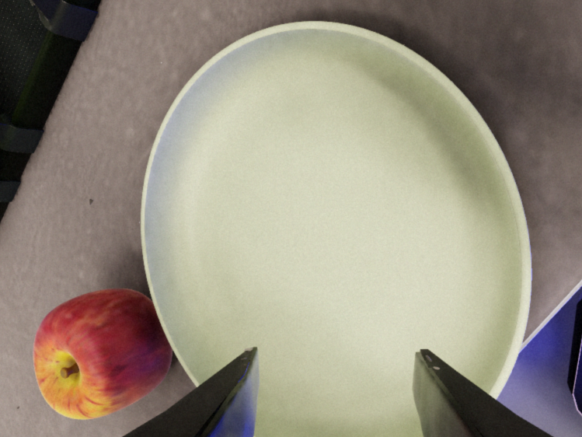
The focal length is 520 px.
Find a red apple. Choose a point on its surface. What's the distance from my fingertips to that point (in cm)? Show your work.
Where the fingertips would meet: pixel (333, 370), depth ≈ 13.0 cm
Red apple: pixel (125, 363), depth ≈ 27.1 cm
Ahead = object depth − fingertip depth = 27.1 − 13.0 = 14.1 cm
Right of the fingertips ≈ -9.9 cm
Down from the fingertips ≈ 4.0 cm
Total distance = √(ahead² + right² + down²) = √(14.1² + (-9.9)² + 4.0²) = 17.7 cm
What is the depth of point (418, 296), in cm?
21.9
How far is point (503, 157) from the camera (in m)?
0.171
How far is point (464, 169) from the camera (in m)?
0.201
